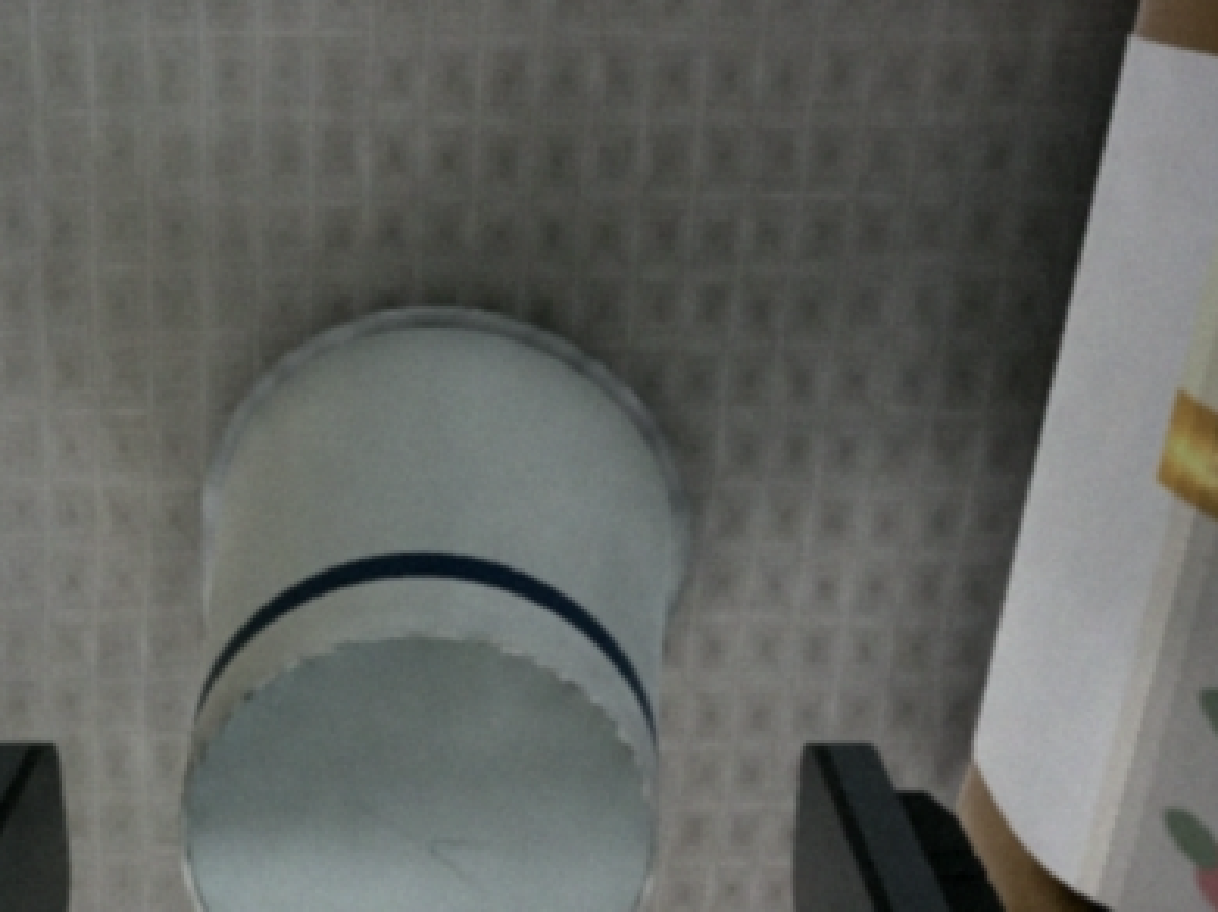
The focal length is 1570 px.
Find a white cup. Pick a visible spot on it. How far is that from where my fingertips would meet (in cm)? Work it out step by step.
Where the fingertips would meet: pixel (431, 798), depth ≈ 17.3 cm
White cup: pixel (445, 710), depth ≈ 16.1 cm
Forward = object depth − fingertip depth = 16.1 − 17.3 = -1.2 cm
Right of the fingertips ≈ 0.2 cm
Down from the fingertips ≈ -1.2 cm
Total distance = √(forward² + right² + down²) = √((-1.2)² + 0.2² + (-1.2)²) = 1.7 cm
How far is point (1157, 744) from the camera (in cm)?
19.5
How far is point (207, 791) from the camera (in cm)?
16.4
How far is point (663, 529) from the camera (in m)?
0.227
